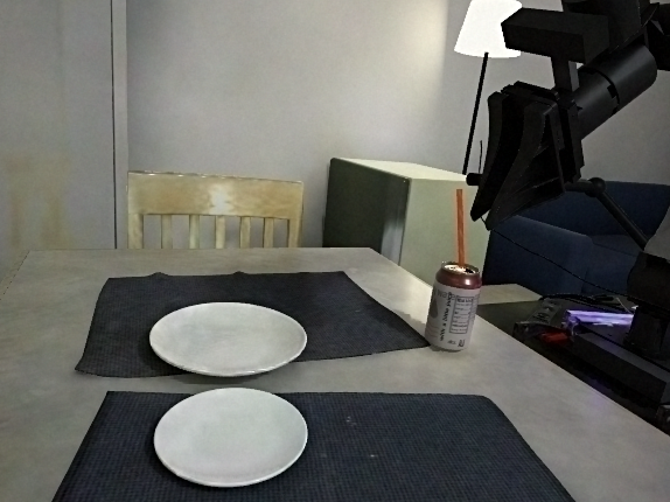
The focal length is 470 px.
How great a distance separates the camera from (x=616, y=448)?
1.663 ft

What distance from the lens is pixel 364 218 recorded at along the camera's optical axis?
7.401 feet

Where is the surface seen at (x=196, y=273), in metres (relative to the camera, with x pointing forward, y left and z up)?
(0.878, 0.258, -0.042)

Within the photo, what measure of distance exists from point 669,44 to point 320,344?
50.8 cm

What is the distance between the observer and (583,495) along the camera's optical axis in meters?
0.433

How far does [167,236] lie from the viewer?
3.704 feet

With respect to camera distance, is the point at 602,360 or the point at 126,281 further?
the point at 126,281

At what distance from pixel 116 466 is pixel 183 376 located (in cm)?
15.1

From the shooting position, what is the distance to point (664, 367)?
648 millimetres

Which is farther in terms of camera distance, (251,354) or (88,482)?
(251,354)

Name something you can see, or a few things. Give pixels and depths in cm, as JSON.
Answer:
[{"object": "red straw", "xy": [459, 235], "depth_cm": 67.8}, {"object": "drink can", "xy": [451, 300], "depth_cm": 65.4}, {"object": "large white plate", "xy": [252, 346], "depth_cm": 62.0}, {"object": "small white plate", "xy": [243, 417], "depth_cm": 47.5}]

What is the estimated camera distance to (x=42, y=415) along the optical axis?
45.5 centimetres

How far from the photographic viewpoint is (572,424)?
54.2 cm

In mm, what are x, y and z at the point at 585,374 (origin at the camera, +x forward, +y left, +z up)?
(711, -377, -185)

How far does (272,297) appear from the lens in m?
0.803

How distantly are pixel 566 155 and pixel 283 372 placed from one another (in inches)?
15.53

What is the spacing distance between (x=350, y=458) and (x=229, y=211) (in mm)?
847

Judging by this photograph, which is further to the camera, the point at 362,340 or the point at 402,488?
the point at 362,340
